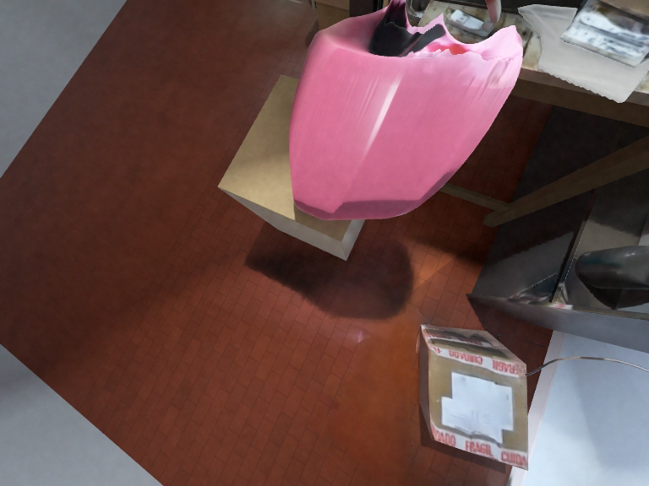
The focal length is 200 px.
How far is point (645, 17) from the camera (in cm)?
38.9
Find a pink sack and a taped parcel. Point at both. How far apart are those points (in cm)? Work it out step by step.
Pink sack: at (368, 81), depth ≈ 33.4 cm
Taped parcel: at (465, 408), depth ≈ 80.5 cm
Offset across the image ≈ 105.3 cm
Depth offset = 80.5 - 33.4 = 47.1 cm
Total distance = sqrt(offset across the image^2 + depth offset^2) = sqrt(105.3^2 + 47.1^2) = 115.4 cm
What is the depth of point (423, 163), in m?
0.377
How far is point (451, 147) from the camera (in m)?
0.354
